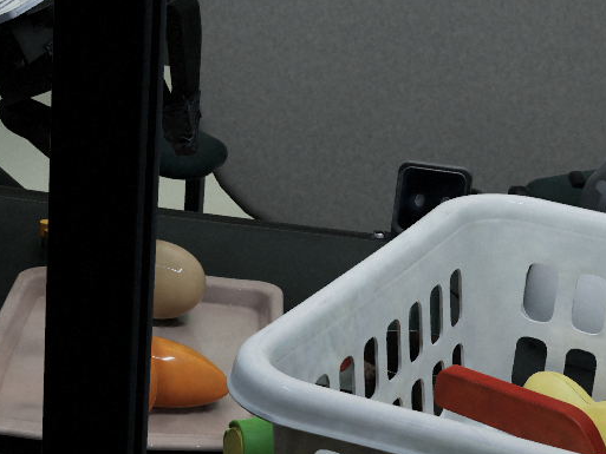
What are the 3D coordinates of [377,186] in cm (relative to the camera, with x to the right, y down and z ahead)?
(7.1, -3.9, 181.6)

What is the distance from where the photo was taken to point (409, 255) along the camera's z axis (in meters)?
0.84

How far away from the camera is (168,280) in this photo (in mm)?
1011

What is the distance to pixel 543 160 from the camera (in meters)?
1.78

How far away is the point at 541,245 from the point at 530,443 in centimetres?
26.6

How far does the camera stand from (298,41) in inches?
70.96

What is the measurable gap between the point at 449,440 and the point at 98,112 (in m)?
0.29

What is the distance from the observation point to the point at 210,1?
181.4 cm

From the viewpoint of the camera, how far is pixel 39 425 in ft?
2.87

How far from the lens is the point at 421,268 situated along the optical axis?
2.805 ft

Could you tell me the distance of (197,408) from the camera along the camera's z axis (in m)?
0.93

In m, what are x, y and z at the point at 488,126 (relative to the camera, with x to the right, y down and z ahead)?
(0.175, -0.095, 1.785)

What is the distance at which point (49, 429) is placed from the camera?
42.4 cm

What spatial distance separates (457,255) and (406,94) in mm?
906

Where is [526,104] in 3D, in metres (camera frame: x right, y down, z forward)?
(0.209, -0.115, 1.776)
